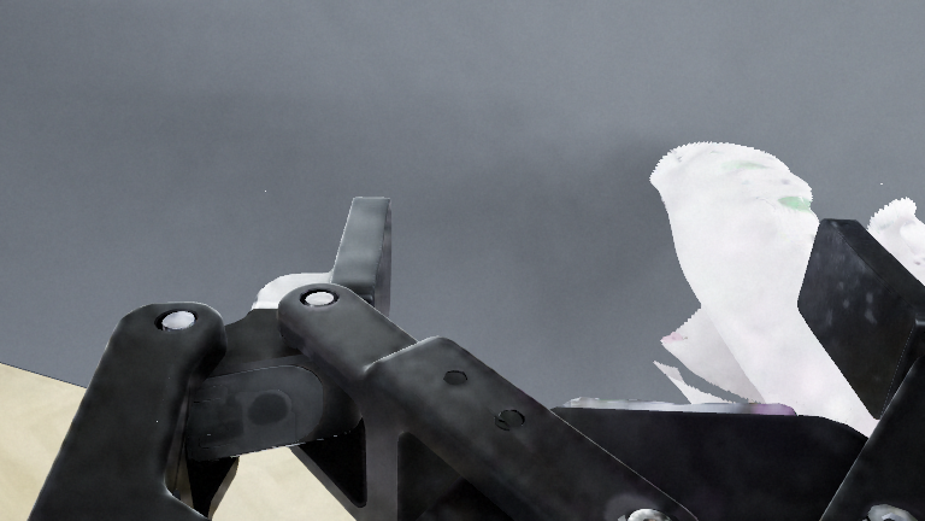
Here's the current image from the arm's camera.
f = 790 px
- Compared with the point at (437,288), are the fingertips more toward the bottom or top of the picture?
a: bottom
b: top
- b: top
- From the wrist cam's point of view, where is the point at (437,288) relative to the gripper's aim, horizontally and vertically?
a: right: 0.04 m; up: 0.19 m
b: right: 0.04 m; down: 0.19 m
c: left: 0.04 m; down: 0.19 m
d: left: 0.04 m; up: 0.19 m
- c: left: 0.04 m; down: 0.19 m
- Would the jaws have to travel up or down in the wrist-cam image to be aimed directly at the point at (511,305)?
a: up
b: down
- b: down
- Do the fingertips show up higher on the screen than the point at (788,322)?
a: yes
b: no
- a: yes
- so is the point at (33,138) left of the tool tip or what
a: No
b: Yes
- b: Yes
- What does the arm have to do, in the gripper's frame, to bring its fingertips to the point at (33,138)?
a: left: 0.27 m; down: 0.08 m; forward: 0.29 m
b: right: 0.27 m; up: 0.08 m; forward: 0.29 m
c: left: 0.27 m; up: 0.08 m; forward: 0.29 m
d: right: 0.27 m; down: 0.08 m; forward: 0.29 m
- a: left: 0.27 m; down: 0.08 m; forward: 0.29 m
